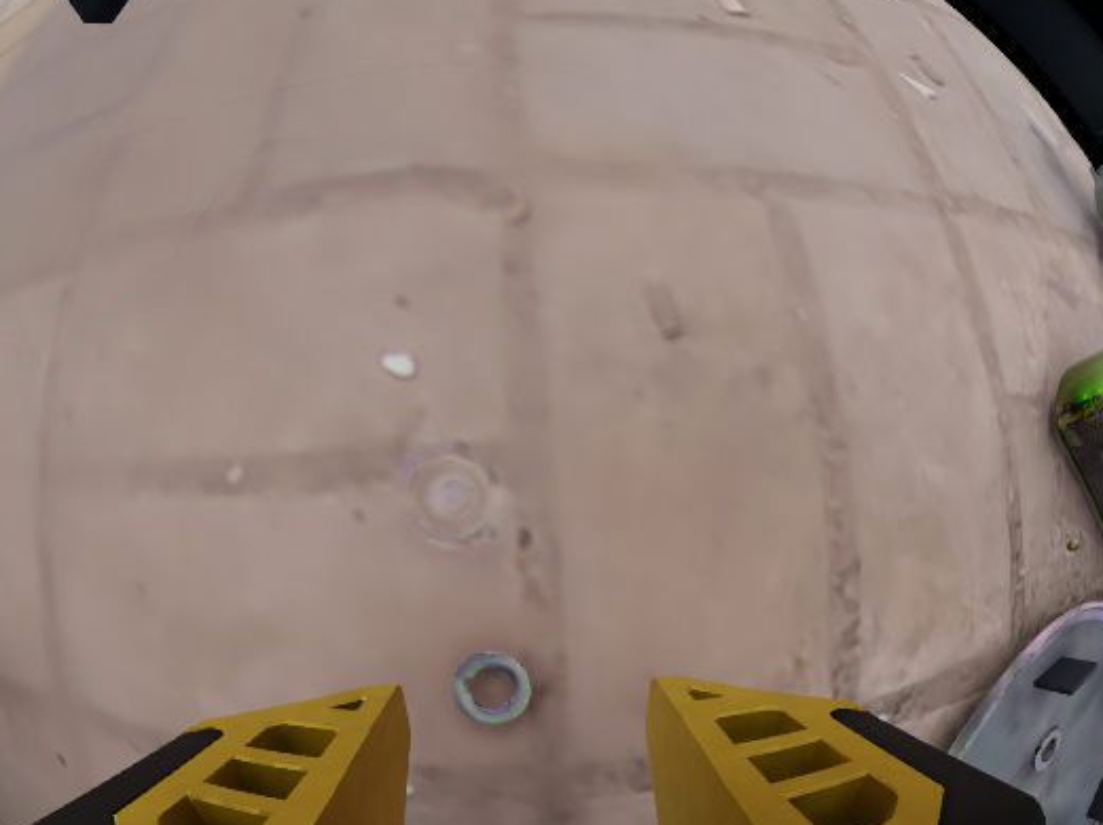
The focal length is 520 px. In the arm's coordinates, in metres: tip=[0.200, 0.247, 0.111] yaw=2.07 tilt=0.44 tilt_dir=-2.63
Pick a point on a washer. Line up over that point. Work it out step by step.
Washer: at (511, 663)
Going straight down, the gripper lands at: (527, 634)
Error right in the picture ≈ -0.005 m
Error up in the picture ≈ -0.007 m
Picture right, in the arm's axes = (cos(yaw), sin(yaw)) = (cos(2.07), sin(2.07)) = (-0.479, 0.878)
Picture up, in the arm's axes = (-sin(yaw), cos(yaw)) = (-0.878, -0.479)
Move = error right × picture right + error up × picture up = -0.005 × (-0.479, 0.878) + (-0.007) × (-0.878, -0.479) = (0.009, -0.001) m
Target = tip + move = (0.200, 0.247) + (0.009, -0.001) = (0.209, 0.246) m
Distance to move = √(0.009² + (-0.001)²) = 0.009 m
Lined up already (within 0.02 m)? 0.009 < 0.02, so yes
